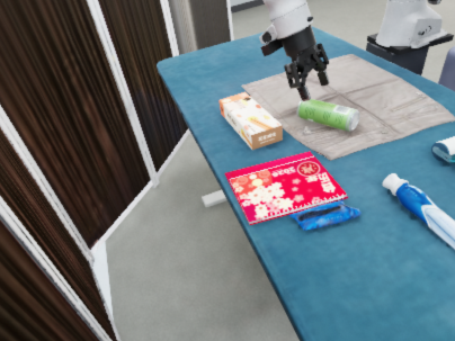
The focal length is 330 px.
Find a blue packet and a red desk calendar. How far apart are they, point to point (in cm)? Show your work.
Blue packet: at (311, 218), depth: about 64.1 cm
Red desk calendar: at (269, 182), depth: about 74.4 cm
Difference across the image: about 8.8 cm
Depth difference = 74.4 - 64.1 = 10.3 cm
Distance = sqrt(difference across the image^2 + depth difference^2) = sqrt(8.8^2 + 10.3^2) = 13.5 cm
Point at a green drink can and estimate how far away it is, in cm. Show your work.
Position in the image: (317, 115)
Opposite edges: (297, 106), (357, 121)
Span in the image = sqrt((357 - 297)^2 + (121 - 106)^2) = 62 px
True span: about 15.4 cm
Distance = focal length * true span / span in the image = 330 * 15.4 / 62 = 82.0 cm
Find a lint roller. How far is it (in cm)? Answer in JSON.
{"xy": [442, 151], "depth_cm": 69.9}
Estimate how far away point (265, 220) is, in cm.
67.4
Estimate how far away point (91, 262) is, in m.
1.577
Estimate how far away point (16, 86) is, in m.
1.124
